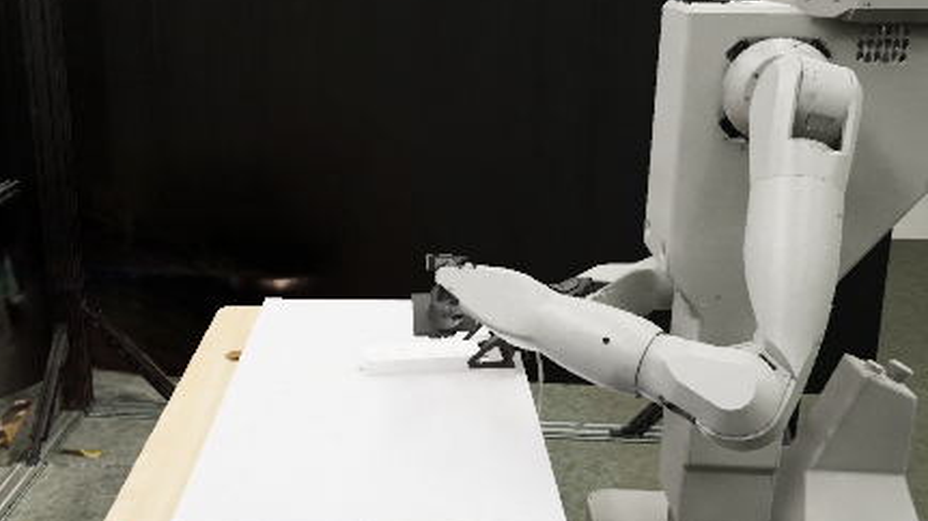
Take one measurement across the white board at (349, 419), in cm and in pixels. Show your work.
Real span ≈ 50.2 cm
Opposite edges: (215, 417), (538, 423)
Apparent span = √((538 - 215)² + (423 - 417)²) = 323 px
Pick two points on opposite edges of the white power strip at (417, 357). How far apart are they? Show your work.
Real span ≈ 18.9 cm
Opposite edges: (361, 361), (471, 355)
Apparent span = √((471 - 361)² + (361 - 355)²) = 110 px
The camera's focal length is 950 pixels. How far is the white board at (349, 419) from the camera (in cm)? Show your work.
Depth = focal length · real span / apparent span = 950 · 50.2 / 323 = 147.6 cm
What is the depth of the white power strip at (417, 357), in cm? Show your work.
Depth = focal length · real span / apparent span = 950 · 18.9 / 110 = 163.2 cm
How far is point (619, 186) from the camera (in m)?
2.91
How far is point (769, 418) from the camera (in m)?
1.12
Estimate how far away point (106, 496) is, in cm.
241.6
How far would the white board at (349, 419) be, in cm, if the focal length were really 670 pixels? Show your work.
Depth = focal length · real span / apparent span = 670 · 50.2 / 323 = 104.1 cm
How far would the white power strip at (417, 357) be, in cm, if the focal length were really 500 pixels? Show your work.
Depth = focal length · real span / apparent span = 500 · 18.9 / 110 = 85.9 cm
